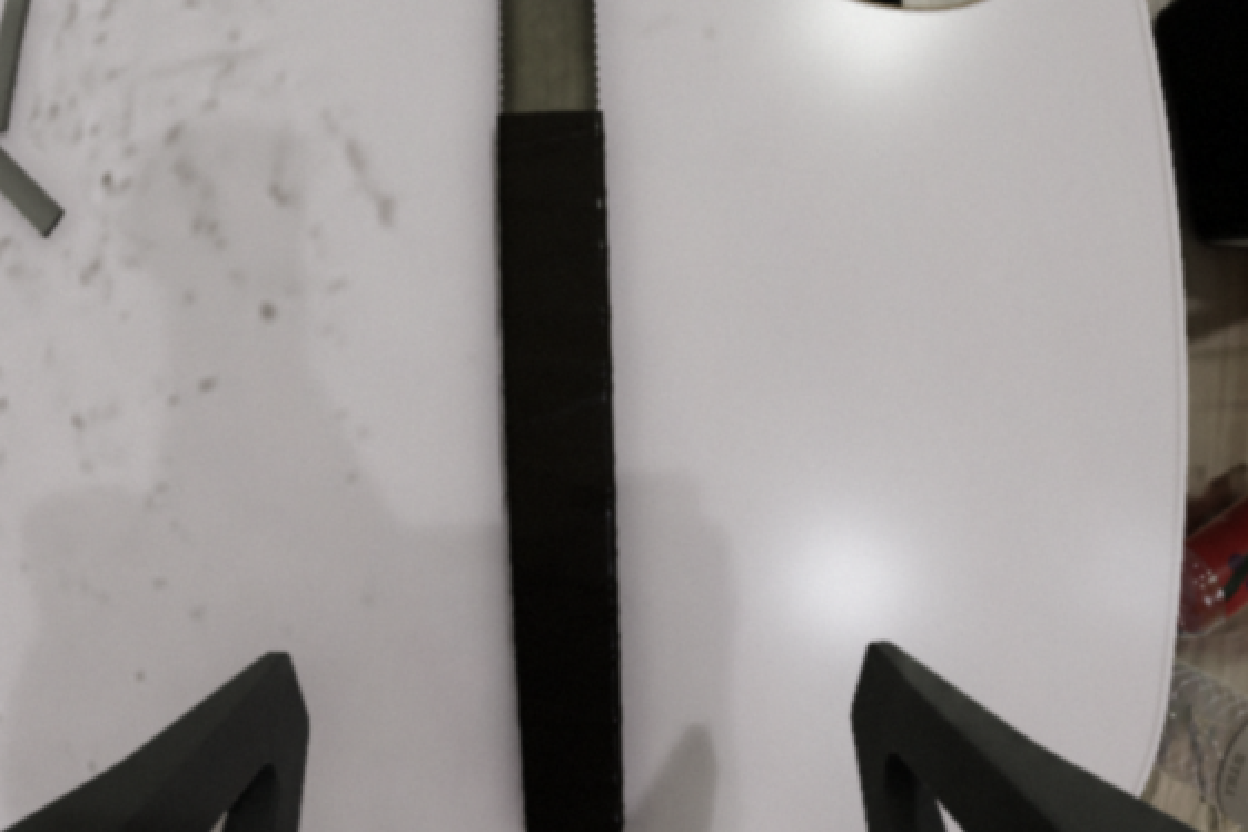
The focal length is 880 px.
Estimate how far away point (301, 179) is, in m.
0.14
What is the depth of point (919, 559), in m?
0.15
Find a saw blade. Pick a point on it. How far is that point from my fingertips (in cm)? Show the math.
Where the fingertips would meet: pixel (579, 686), depth ≈ 11.3 cm
Saw blade: pixel (579, 526), depth ≈ 14.6 cm
Ahead = object depth - fingertip depth = 14.6 - 11.3 = 3.3 cm
Right of the fingertips ≈ 0.0 cm
Down from the fingertips ≈ -2.1 cm
Straight-line distance = √(ahead² + right² + down²) = √(3.3² + 0.0² + (-2.1)²) = 3.9 cm
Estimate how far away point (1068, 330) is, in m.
0.15
